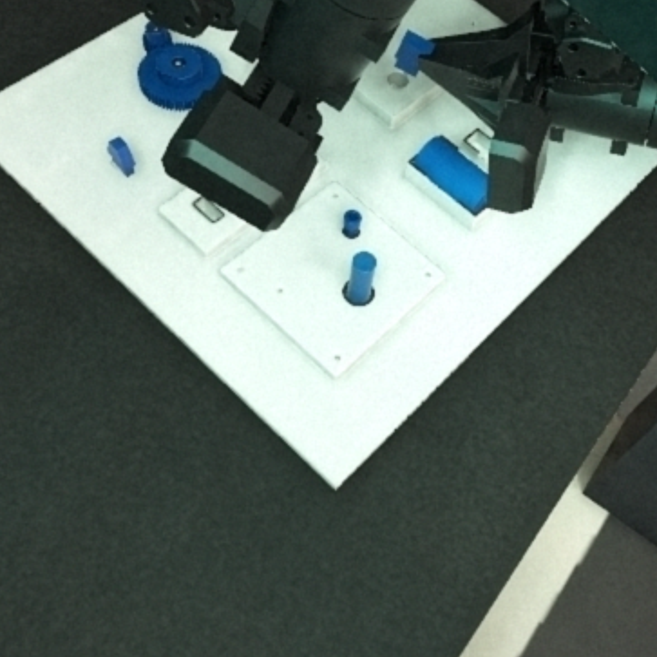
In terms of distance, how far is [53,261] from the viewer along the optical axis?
0.591 m

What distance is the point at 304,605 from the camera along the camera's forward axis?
500 millimetres

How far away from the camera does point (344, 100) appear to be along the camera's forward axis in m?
0.409

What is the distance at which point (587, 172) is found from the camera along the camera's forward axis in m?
0.648

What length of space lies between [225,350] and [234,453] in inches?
2.66

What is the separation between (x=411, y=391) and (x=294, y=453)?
0.277ft

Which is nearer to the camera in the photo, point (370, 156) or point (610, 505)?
point (370, 156)

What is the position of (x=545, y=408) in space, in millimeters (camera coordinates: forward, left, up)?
(563, -145, -53)

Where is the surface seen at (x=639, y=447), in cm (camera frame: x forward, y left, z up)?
(95.5, -35.4, -13.6)

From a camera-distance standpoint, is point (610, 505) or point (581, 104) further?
point (610, 505)

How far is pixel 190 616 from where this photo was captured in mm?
495

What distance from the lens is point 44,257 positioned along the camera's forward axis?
592mm

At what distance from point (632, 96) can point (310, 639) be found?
0.364 metres

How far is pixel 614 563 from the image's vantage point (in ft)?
3.581

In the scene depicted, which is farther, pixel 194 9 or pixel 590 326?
pixel 590 326

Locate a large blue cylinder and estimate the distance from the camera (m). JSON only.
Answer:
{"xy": [457, 178], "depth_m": 0.600}

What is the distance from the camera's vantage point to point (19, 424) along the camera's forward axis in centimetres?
54.0

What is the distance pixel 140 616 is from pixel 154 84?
0.374m
